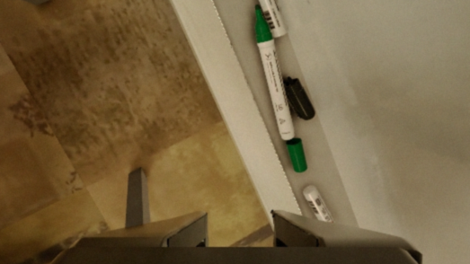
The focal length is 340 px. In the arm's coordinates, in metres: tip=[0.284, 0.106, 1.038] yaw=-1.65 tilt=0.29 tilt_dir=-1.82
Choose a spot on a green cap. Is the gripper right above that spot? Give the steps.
Green cap: at (299, 160)
Where the gripper would land: (150, 66)
Gap right in the picture ≈ 0.108 m
Gap up in the picture ≈ -0.039 m
Picture right, in the arm's axes = (cos(yaw), sin(yaw)) = (cos(-1.65), sin(-1.65)) = (-0.079, -0.997)
Picture up, in the arm's axes = (-sin(yaw), cos(yaw)) = (0.997, -0.079)
Move = gap right × picture right + gap up × picture up = 0.108 × (-0.079, -0.997) + (-0.039) × (0.997, -0.079) = (-0.047, -0.105) m
Target = tip + move = (0.284, 0.106) + (-0.047, -0.105) = (0.237, 0.001) m
Length of the move = √((-0.047)² + (-0.105)²) = 0.115 m
Lined up (within 0.02 m)? 0.115 ≥ 0.02, so no
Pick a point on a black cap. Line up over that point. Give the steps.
Black cap: at (301, 101)
Where the gripper would land: (150, 66)
Gap right in the picture ≈ 0.109 m
Gap up in the picture ≈ 0.019 m (as if seen from straight overhead; perspective puts the point's pixel below the landing spot)
Picture right, in the arm's axes = (cos(yaw), sin(yaw)) = (cos(-1.65), sin(-1.65)) = (-0.079, -0.997)
Picture up, in the arm's axes = (-sin(yaw), cos(yaw)) = (0.997, -0.079)
Move = gap right × picture right + gap up × picture up = 0.109 × (-0.079, -0.997) + 0.019 × (0.997, -0.079) = (0.010, -0.110) m
Target = tip + move = (0.284, 0.106) + (0.010, -0.110) = (0.294, -0.004) m
Length of the move = √(0.010² + (-0.110)²) = 0.110 m
Lined up before moving (within 0.02 m)? 0.110 ≥ 0.02, so no
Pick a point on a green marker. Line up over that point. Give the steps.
Green marker: at (261, 30)
Where the gripper would land: (150, 66)
Gap right in the picture ≈ 0.069 m
Gap up in the picture ≈ 0.086 m
Picture right, in the arm's axes = (cos(yaw), sin(yaw)) = (cos(-1.65), sin(-1.65)) = (-0.079, -0.997)
Picture up, in the arm's axes = (-sin(yaw), cos(yaw)) = (0.997, -0.079)
Move = gap right × picture right + gap up × picture up = 0.069 × (-0.079, -0.997) + 0.086 × (0.997, -0.079) = (0.080, -0.076) m
Target = tip + move = (0.284, 0.106) + (0.080, -0.076) = (0.364, 0.030) m
Length of the move = √(0.080² + (-0.076)²) = 0.110 m
Lined up before moving (within 0.02 m)? 0.110 ≥ 0.02, so no
